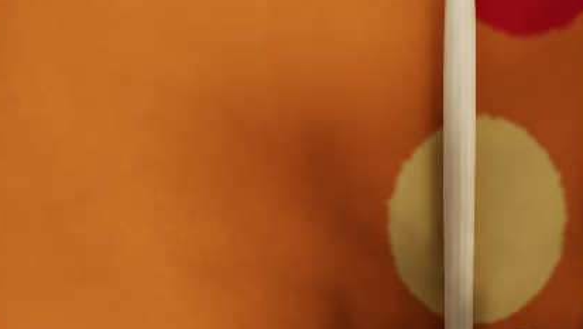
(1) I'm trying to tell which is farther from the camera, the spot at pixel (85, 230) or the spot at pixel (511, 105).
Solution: spot at pixel (85, 230)
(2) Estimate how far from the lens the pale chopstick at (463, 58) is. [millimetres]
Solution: 82
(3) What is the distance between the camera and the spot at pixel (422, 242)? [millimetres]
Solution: 102
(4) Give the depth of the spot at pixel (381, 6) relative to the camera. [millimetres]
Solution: 86
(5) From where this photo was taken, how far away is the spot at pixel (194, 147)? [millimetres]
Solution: 103
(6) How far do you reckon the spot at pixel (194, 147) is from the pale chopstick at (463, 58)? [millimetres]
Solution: 47
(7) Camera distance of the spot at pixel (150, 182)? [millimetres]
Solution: 108
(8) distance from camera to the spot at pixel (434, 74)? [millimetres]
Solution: 89
